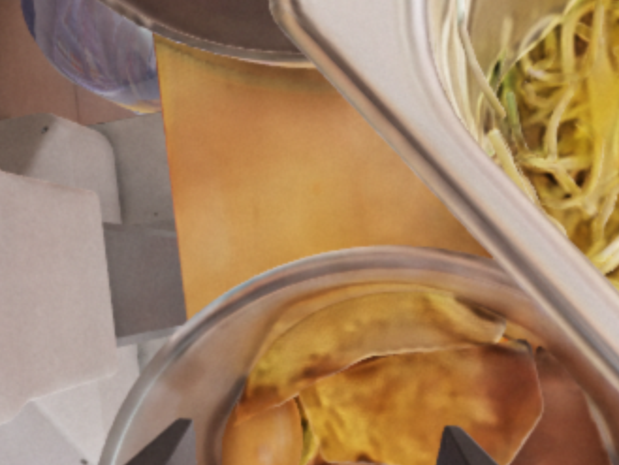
the yellow tofu slice seen at 349,407 vs the point at 320,464 closer to fingers	the yellow tofu slice seen at 349,407
gap fingertips the tofu slice seen at 463,324	13.1 centimeters
the egg seen at 247,447 lateral position vs fingertips	3.4 centimeters to the left
the egg seen at 247,447 forward offset from the fingertips along the gripper's pointing direction	10.1 centimeters
